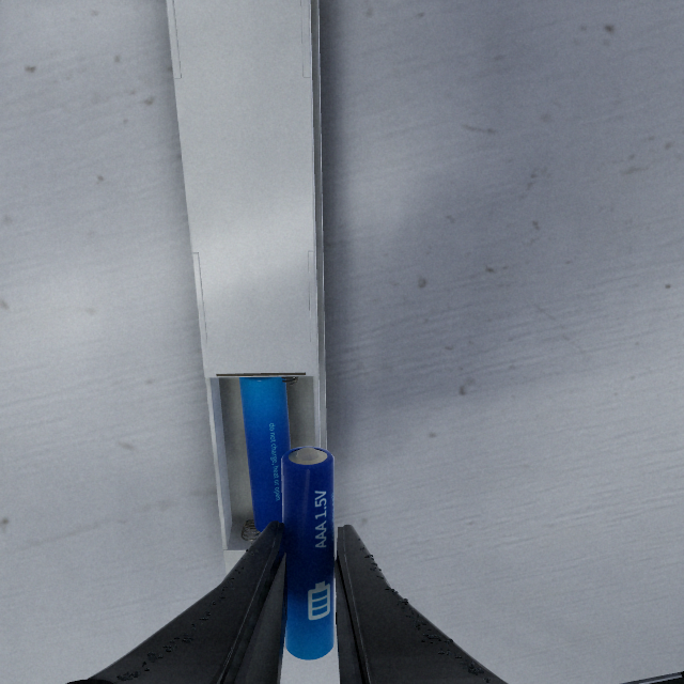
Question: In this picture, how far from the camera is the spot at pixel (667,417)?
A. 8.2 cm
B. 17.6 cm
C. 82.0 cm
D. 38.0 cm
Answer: B.

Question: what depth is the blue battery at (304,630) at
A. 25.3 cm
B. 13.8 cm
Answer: B.

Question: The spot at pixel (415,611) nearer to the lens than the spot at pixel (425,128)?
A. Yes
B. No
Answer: A.

